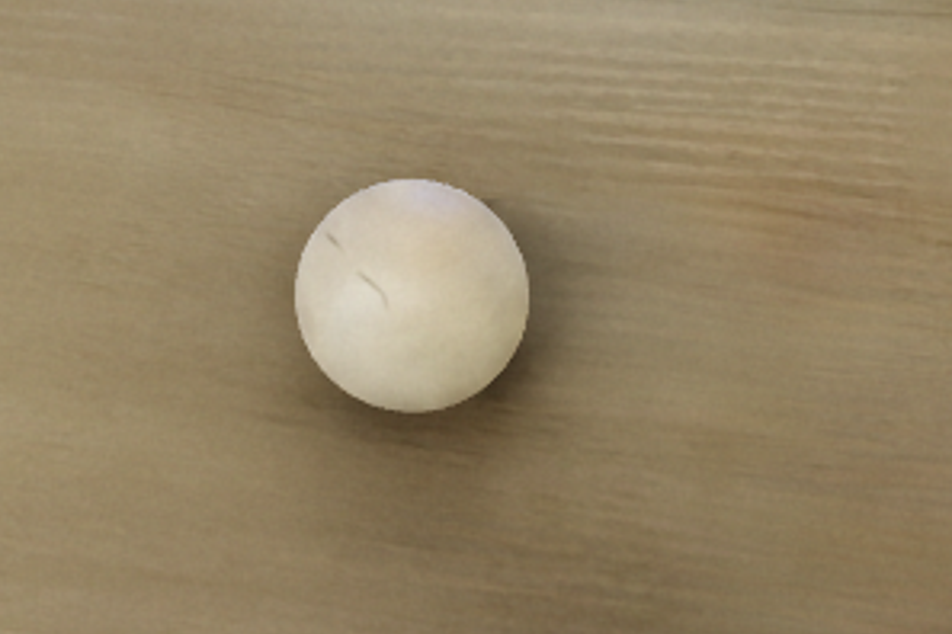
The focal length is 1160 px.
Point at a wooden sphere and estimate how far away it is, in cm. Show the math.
Position in the image: (399, 296)
Edge pixels: (294, 296), (528, 296)
Size in pixels = 528 - 294 = 234 px
True size: about 4.0 cm
Distance = focal length * true size / size in pixels = 1160 * 4.0 / 234 = 19.8 cm
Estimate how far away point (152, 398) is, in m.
0.23
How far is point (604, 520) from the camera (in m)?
0.22
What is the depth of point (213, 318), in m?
0.23
